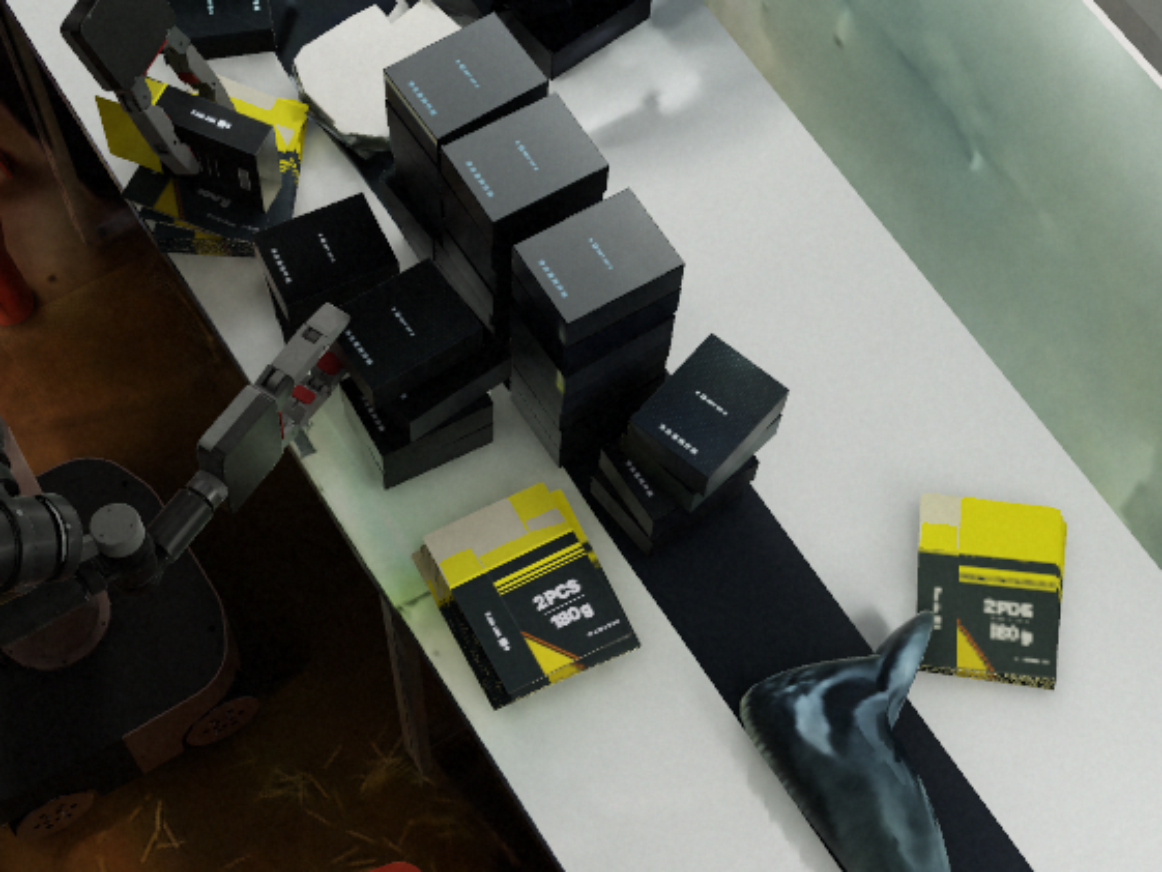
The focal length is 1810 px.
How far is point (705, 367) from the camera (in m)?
2.327
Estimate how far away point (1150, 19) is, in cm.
182.3
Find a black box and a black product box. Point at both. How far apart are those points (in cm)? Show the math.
Black box: pixel (396, 448), depth ≈ 239.7 cm
Black product box: pixel (425, 332), depth ≈ 233.8 cm
Gap in the image plane ≈ 14.9 cm
Depth gap = 239.7 - 233.8 = 5.9 cm
Total distance = √(gap in the image plane² + depth gap²) = √(14.9² + 5.9²) = 16.0 cm
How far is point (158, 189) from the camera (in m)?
2.623
